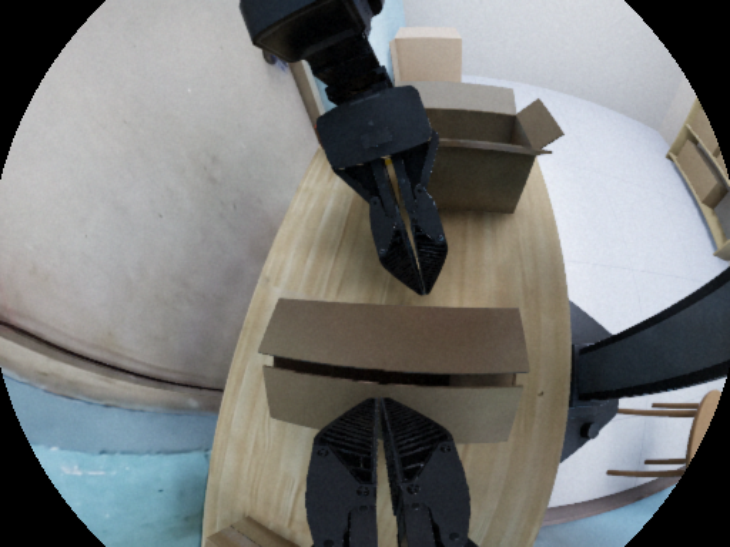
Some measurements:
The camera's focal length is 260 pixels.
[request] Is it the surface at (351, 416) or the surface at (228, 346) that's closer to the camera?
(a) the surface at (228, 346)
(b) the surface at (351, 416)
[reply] b
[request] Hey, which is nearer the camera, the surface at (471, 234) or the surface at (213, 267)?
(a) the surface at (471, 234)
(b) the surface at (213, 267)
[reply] a
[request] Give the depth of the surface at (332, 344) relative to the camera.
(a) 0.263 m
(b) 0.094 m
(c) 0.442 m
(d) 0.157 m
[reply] d
